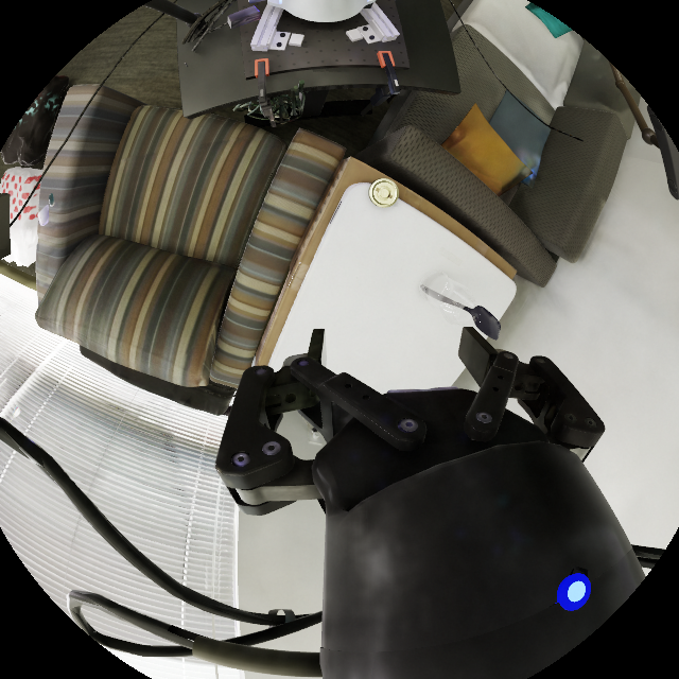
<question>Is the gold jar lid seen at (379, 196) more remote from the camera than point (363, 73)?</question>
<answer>Yes.</answer>
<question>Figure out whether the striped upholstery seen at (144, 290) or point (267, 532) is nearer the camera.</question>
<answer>striped upholstery seen at (144, 290)</answer>
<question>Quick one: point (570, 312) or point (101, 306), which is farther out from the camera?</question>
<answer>point (570, 312)</answer>
